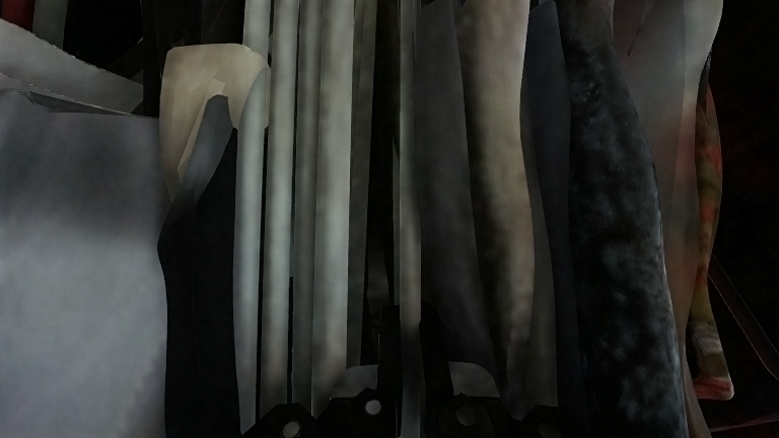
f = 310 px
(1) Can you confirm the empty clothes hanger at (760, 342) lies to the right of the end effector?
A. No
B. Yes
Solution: B
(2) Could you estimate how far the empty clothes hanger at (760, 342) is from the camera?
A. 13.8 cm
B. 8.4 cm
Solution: A
